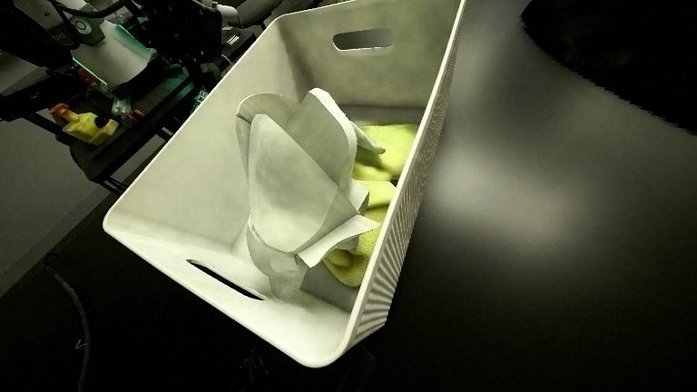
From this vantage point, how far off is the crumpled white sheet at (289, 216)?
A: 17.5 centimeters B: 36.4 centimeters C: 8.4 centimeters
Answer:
A: 17.5 centimeters
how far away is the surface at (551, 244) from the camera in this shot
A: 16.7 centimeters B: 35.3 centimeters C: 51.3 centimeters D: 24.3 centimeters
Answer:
D: 24.3 centimeters
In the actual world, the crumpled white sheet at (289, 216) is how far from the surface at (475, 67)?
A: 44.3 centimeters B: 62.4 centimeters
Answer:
A: 44.3 centimeters
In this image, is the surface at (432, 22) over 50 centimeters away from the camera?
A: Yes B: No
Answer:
B: No
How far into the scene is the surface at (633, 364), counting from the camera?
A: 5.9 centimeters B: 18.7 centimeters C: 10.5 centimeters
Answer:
B: 18.7 centimeters
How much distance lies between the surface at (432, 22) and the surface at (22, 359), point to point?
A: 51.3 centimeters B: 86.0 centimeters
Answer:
B: 86.0 centimeters
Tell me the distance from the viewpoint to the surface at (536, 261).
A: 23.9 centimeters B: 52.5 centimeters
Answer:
A: 23.9 centimeters
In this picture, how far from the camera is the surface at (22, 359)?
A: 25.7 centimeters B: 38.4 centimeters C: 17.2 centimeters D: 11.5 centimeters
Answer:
B: 38.4 centimeters
